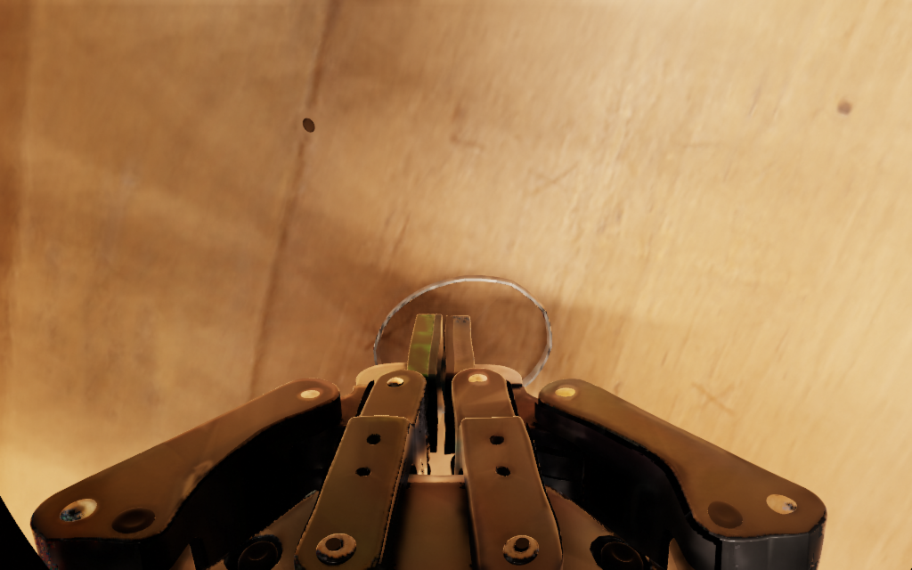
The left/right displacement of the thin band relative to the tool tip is 20 mm left.
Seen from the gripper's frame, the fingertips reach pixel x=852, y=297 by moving 121 mm right, 11 mm up and 10 mm forward.
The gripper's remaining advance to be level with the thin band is 9 mm.
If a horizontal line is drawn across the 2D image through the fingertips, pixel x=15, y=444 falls below it.
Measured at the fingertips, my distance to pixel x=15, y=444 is 149 mm.
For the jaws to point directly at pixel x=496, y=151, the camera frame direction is up.
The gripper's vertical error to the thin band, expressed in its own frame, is 4 mm down.
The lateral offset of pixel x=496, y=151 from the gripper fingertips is 15 mm right.
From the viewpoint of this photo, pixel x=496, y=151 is 186 mm away.
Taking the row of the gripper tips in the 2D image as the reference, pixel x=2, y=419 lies below it.
